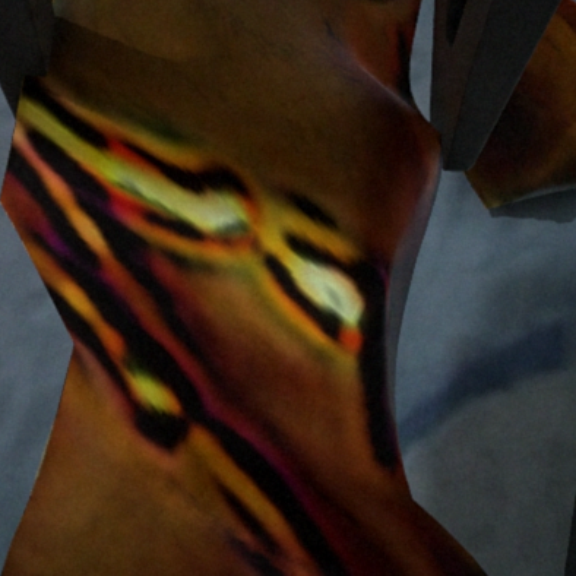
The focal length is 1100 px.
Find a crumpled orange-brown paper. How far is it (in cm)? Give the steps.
Position in the image: (236, 113)
Endpoints: (25, 248), (420, 246)
Span in the image = √((420 − 25)² + (248 − 246)²) = 395 px
Actual span ≈ 4.0 cm
Depth = focal length × actual span / span in the image = 1100 × 4.0 / 395 = 11.1 cm
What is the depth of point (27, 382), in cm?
19.7
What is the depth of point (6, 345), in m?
0.201
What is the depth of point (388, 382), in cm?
10.4
